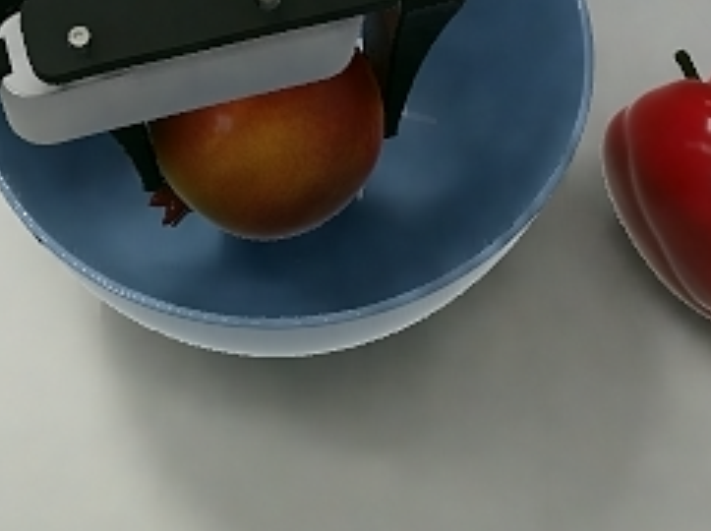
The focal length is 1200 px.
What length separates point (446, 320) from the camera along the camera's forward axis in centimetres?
45.5

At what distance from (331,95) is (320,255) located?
0.302ft

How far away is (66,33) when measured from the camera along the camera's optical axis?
0.885 feet

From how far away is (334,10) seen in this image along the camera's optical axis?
0.906 feet

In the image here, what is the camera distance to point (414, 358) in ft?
1.47

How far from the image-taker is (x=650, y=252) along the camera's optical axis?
1.459ft

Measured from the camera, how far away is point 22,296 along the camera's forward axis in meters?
0.45

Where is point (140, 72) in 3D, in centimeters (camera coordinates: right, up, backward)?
(-4.9, 4.4, -27.4)

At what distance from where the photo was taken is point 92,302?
45.2 centimetres

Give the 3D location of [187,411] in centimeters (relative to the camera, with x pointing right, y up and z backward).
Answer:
(-6.1, -5.3, -43.5)

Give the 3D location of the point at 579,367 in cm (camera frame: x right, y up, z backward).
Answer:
(8.1, -3.7, -44.9)

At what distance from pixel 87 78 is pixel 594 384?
0.801ft

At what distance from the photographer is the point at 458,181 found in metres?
0.45

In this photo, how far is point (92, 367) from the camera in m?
0.44

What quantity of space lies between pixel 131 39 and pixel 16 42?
0.03 metres

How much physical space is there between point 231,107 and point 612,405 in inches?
7.00
